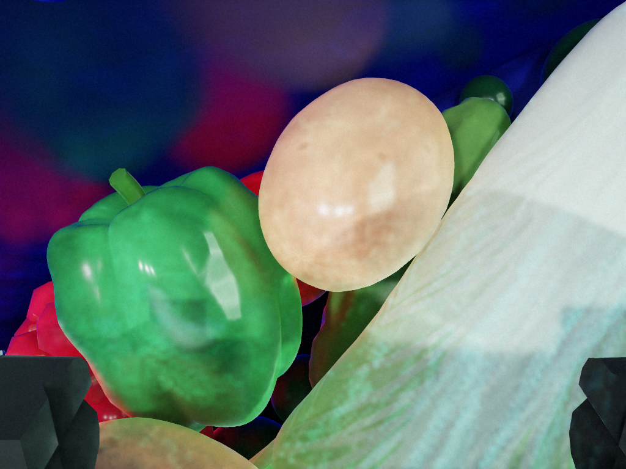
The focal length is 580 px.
<question>Between point [338, 270] and point [224, 124], how much farther out is the latter? I need it in centimeters. Reply in plain English.</question>
<answer>That's about 3.3 centimetres.</answer>
<question>Compute the depth of the brown oval food at [376, 198] in camera coordinates. I need it in centimeters. Reply in plain English.</question>
<answer>15.1 centimetres, roughly.</answer>
<question>What's the distance from my viewpoint to the green pepper at [160, 317]? I need it in centimeters. Reply in plain English.</question>
<answer>About 15.5 centimetres from the camera.</answer>
<question>Camera-wise, point [84, 227] or point [596, 414], which is closer? Reply in plain English.</question>
<answer>Closer: point [596, 414]</answer>
<question>Tell me which of point [427, 141] and point [523, 21] sits nearer to the lens. Reply in plain English.</question>
<answer>Point [427, 141] is in front.</answer>
<question>Depth to point [353, 104], please. I need it in centimeters. Reply in plain English.</question>
<answer>It's about 16.5 centimetres away.</answer>
